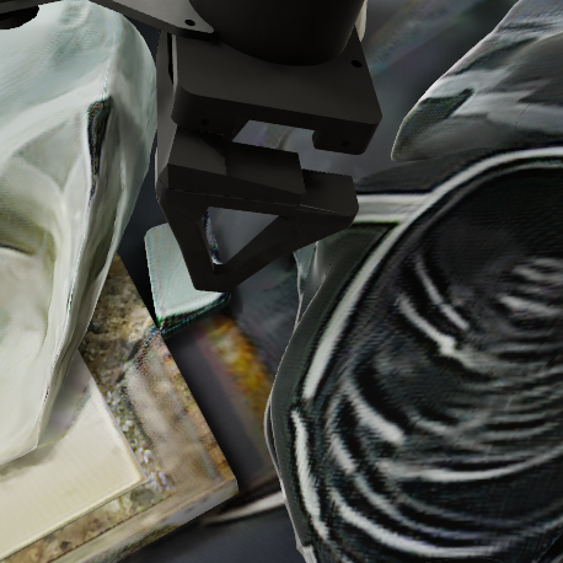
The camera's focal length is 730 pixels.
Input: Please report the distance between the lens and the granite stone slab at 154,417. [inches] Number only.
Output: 11.6
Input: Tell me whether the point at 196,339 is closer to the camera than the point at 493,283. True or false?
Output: False.
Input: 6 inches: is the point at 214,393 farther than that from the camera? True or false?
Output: True.
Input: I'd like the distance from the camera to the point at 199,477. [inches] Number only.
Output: 10.9
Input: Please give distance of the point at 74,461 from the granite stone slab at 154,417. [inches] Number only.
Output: 1.4
